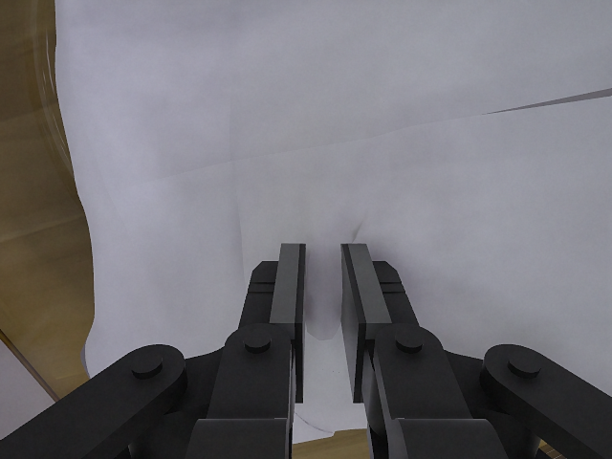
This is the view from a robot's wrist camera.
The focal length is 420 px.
Please tell me the depth of the point at (x=500, y=330) as seen from the camera. (Unit: metres) Answer: 0.11
Which would the camera see as farther away: the point at (x=163, y=222) or the point at (x=401, y=57)? Answer: point at (x=163, y=222)
how far the point at (x=73, y=54) from the point at (x=401, y=57)
(Unit: metres) Answer: 0.14
What's nearer the camera in this picture, the point at (x=546, y=125) or the point at (x=243, y=131)? Answer: point at (x=546, y=125)
Tell me the distance from the viewpoint to the point at (x=73, y=54). (Unit: metres) Answer: 0.18
